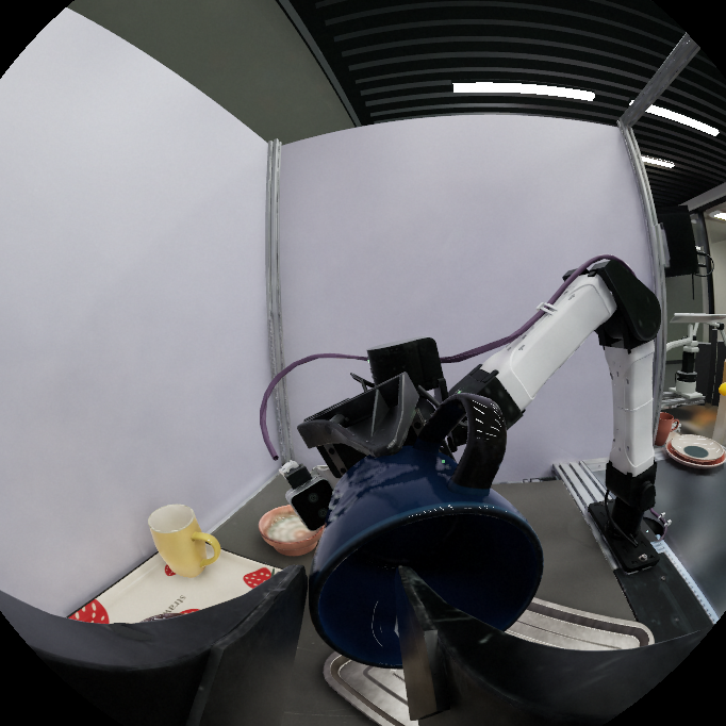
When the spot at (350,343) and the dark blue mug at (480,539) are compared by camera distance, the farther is the spot at (350,343).
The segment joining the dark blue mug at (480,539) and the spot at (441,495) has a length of 7.8 cm.
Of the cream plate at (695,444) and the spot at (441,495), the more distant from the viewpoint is the cream plate at (695,444).
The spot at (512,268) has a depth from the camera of 63.9 cm.
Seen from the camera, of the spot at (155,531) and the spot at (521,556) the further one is the spot at (155,531).
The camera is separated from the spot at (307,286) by 77.6 cm.
